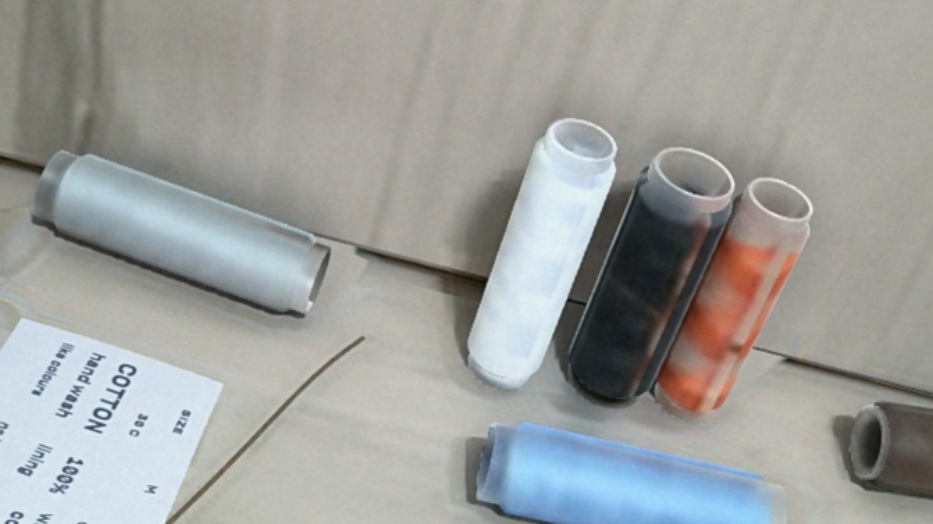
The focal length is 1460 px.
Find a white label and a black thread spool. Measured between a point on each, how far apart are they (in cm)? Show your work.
White label: pixel (103, 478), depth ≈ 26.5 cm
Black thread spool: pixel (693, 198), depth ≈ 28.4 cm
Offset across the image ≈ 12.1 cm
Depth offset = 28.4 - 26.5 = 1.9 cm
Distance = √(offset across the image² + depth offset²) = √(12.1² + 1.9²) = 12.2 cm
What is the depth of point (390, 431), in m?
0.29
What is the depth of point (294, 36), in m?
0.31
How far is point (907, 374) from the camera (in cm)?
35.1
